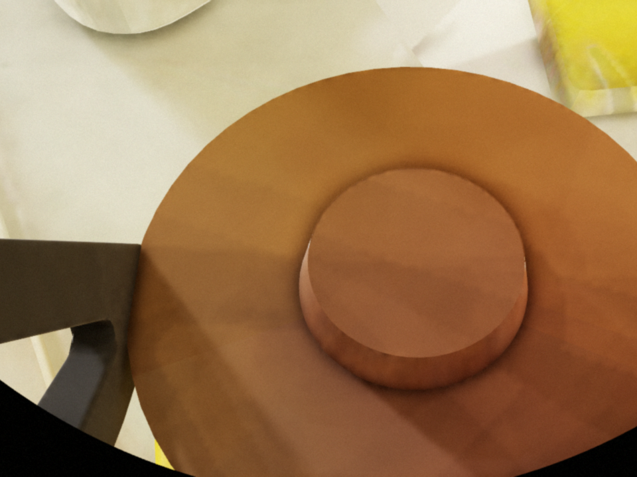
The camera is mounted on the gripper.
**Question:** Measure pixel (89, 244) to pixel (592, 345), straight line. (in inches) No need to be exact. Digits only.
**Answer:** 3

**Question:** For this image, determine the depth of pixel (373, 403). (in inches) No need to be exact. Digits only.
**Answer:** 3

**Question:** How far is pixel (373, 403) located from pixel (577, 381)? (in inches) No need to be exact. Digits only.
**Answer:** 1

**Question:** What distance separates pixel (89, 244) from the camera? (in inches) No need to be exact. Digits only.
**Answer:** 3

**Question:** Along the viewing direction, how far away is pixel (592, 345)? (in inches) No need to be exact. Digits only.
**Answer:** 3

**Question:** I need to know: is pixel (577, 381) over 4 inches from the camera? True or false?
**Answer:** false

